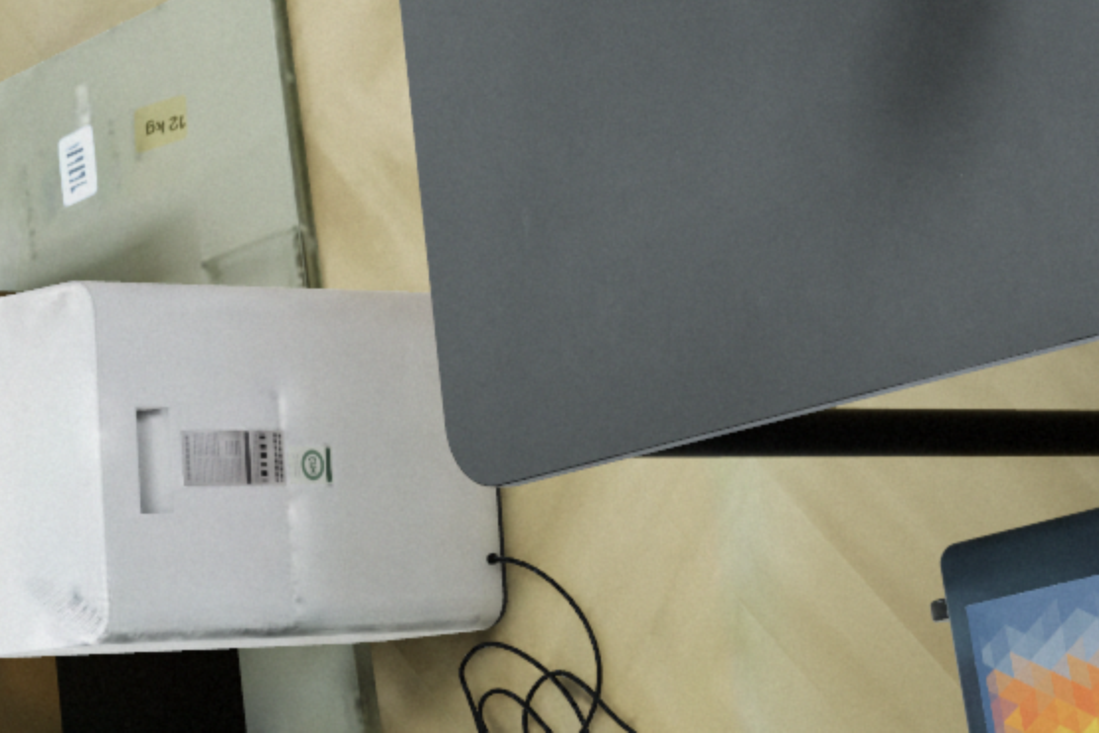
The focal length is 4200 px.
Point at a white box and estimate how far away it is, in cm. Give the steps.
Pixel: (135, 514)
Endpoints: (221, 286), (236, 647)
Size in pixels = √((236 − 221)² + (647 − 286)²) = 361 px
True size ≈ 34.6 cm
Distance = focal length × true size / size in pixels = 4200 × 34.6 / 361 = 402.5 cm
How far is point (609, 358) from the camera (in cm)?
305.8
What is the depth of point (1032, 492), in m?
3.740
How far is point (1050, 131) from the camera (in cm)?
276.5
